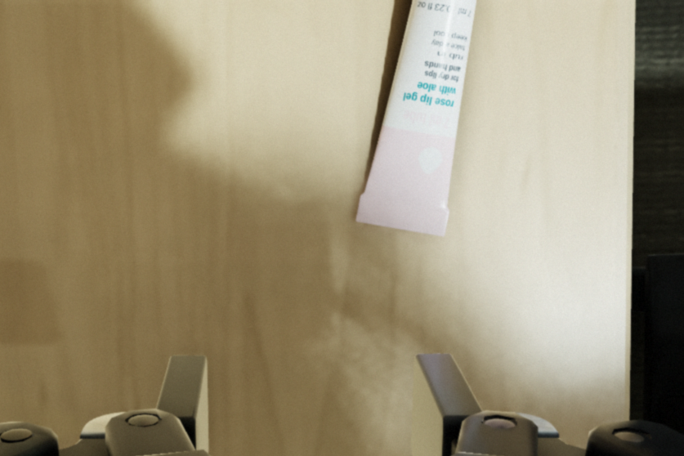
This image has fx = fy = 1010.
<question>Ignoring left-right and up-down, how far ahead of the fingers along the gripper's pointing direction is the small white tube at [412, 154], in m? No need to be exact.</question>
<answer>Approx. 0.07 metres.</answer>
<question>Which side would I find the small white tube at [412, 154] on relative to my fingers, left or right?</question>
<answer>Looks like right.</answer>
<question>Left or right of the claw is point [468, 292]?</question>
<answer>Looks like right.</answer>
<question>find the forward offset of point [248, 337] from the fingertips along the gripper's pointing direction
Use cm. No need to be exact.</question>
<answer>Around 7 centimetres forward.</answer>
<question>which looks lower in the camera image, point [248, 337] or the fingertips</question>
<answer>The fingertips are lower in the camera image.</answer>
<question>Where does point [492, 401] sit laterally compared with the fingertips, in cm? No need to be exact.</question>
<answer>Best guess: 5 centimetres to the right.</answer>
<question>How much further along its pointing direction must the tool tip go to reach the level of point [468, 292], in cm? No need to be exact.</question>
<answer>7 centimetres.</answer>
